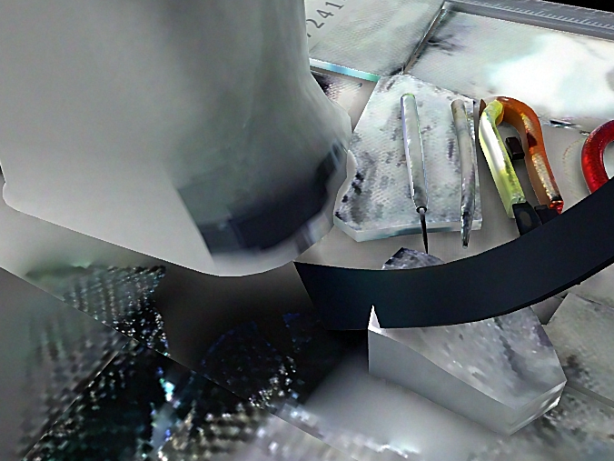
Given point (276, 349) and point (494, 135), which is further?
point (494, 135)

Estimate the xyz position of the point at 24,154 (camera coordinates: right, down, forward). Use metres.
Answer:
(-0.113, -0.031, 0.250)

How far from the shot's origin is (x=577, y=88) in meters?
0.299

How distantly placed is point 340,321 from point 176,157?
0.256 ft

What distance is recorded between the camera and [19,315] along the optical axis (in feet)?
0.761

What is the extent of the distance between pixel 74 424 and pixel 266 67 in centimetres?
13.5

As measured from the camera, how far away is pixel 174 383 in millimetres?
207

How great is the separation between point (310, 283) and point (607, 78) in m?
0.185

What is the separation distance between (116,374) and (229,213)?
0.067 m

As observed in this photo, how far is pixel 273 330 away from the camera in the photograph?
21.8cm

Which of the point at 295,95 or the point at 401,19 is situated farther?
the point at 401,19

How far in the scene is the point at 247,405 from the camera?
0.200m

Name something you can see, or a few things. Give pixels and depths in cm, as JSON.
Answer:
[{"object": "red handled scissors", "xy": [595, 174], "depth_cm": 24.7}, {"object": "black strap", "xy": [460, 286], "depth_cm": 16.0}, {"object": "thin awl", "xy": [414, 145], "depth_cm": 26.0}]

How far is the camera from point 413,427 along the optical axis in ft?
0.624

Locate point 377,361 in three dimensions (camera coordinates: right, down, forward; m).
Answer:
(0.022, 0.040, 0.196)

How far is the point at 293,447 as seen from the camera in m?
0.189

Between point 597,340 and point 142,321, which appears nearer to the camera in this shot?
point 597,340

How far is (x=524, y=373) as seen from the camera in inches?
7.29
